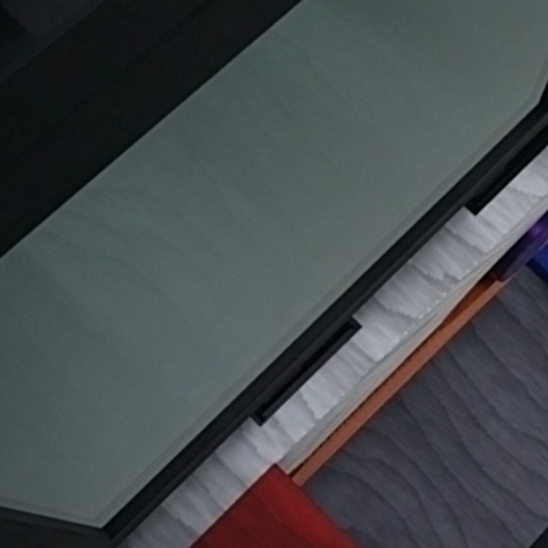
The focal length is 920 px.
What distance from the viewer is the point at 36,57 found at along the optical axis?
4.3cm

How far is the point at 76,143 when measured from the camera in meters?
0.050

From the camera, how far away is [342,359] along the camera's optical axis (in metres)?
0.140

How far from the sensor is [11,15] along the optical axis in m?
0.043

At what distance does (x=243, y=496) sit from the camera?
135 mm

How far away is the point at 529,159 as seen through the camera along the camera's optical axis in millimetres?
148

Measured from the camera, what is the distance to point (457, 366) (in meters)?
0.225

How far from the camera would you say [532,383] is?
223 millimetres

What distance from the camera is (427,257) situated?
0.144m

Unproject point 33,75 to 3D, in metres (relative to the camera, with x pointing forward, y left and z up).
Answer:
(0.044, 0.011, 0.009)
